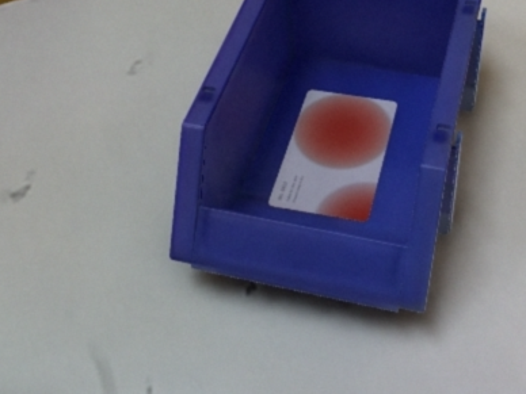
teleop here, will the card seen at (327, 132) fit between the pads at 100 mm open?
yes
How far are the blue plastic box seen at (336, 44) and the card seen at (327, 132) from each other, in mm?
approx 60 mm
